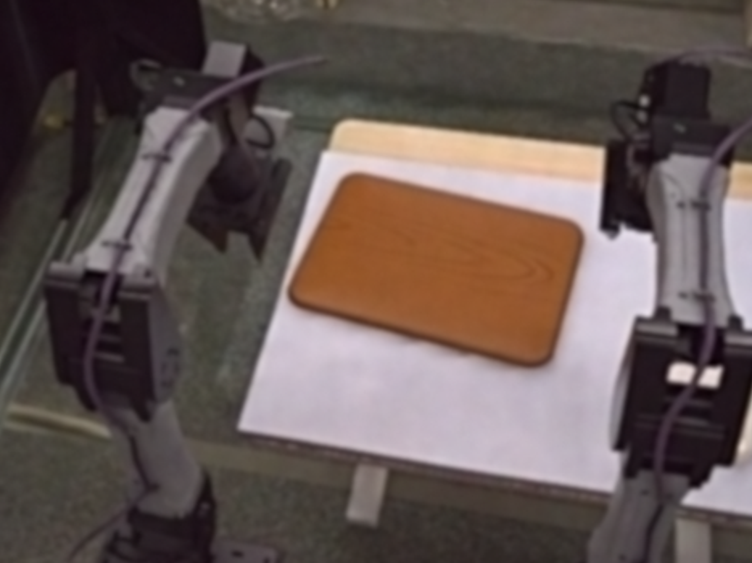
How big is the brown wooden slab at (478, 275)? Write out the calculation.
True size ≈ 37.3 cm
Opposite edges: (314, 232), (569, 299)
Apparent size = √((569 - 314)² + (299 - 232)²) = 264 px
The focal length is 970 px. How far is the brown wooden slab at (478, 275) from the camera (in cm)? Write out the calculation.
Depth = focal length × true size / apparent size = 970 × 37.3 / 264 = 137.0 cm
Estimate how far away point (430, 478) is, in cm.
188.3
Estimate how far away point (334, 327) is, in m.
1.317
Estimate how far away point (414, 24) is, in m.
2.757
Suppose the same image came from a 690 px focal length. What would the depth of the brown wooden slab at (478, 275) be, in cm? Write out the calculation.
Depth = focal length × true size / apparent size = 690 × 37.3 / 264 = 97.5 cm
